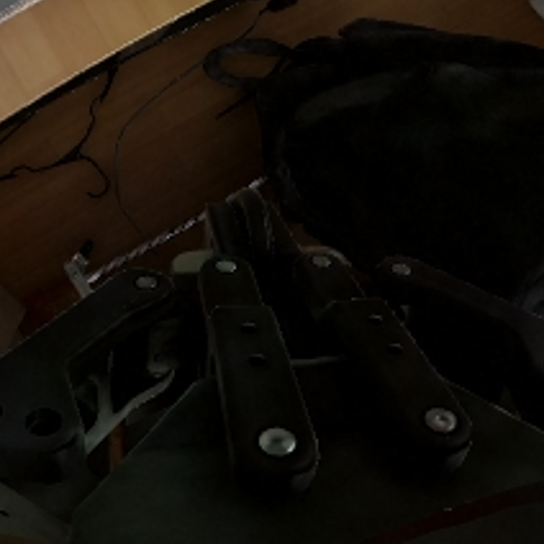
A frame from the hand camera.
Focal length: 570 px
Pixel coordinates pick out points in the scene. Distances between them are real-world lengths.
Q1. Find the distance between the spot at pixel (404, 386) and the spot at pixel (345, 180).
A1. About 89.7 centimeters.

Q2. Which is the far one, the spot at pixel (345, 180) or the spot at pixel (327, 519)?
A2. The spot at pixel (345, 180), it's more distant.

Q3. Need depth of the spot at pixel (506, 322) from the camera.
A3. Its depth is about 11.5 centimeters.

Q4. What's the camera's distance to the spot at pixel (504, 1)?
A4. Approximately 128.0 centimeters.

